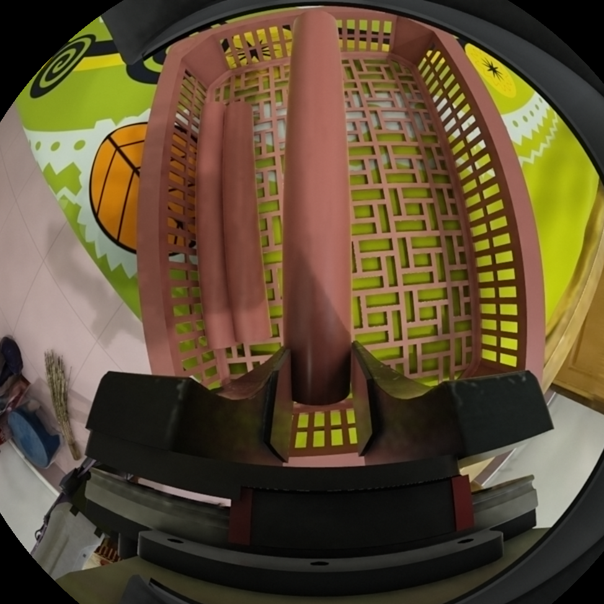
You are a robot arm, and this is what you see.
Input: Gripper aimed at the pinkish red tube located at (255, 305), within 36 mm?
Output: No
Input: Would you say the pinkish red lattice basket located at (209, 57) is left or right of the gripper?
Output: Left
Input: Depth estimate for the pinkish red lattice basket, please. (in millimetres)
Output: 185 mm
